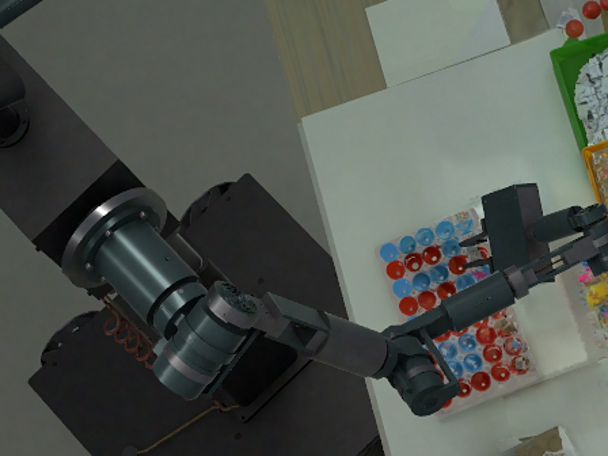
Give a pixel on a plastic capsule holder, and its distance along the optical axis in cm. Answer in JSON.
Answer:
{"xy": [510, 386], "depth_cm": 362.6}

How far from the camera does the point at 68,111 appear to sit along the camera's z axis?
126.99 inches

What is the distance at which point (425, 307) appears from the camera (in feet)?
12.103

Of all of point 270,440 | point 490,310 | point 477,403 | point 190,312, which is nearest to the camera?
point 190,312

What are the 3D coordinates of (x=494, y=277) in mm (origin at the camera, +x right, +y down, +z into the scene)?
(271, 70, 3415)

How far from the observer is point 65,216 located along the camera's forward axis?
125.68 inches

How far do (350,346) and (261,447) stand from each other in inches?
39.52

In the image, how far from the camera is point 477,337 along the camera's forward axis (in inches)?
144.02

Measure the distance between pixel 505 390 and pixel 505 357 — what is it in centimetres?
5.0

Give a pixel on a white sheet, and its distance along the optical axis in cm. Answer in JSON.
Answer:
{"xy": [433, 37], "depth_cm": 387.6}

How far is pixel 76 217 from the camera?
321.4 centimetres

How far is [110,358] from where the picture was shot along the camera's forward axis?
435.5 centimetres

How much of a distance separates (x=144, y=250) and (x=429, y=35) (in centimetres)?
87.5

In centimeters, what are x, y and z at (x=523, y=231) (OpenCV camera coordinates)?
(32.3, 0.5, 353.7)

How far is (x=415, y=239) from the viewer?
3732mm

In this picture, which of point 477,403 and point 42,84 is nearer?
point 42,84

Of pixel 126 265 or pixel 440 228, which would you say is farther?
pixel 440 228

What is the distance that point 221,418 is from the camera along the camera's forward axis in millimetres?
4260

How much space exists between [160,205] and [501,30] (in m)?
0.830
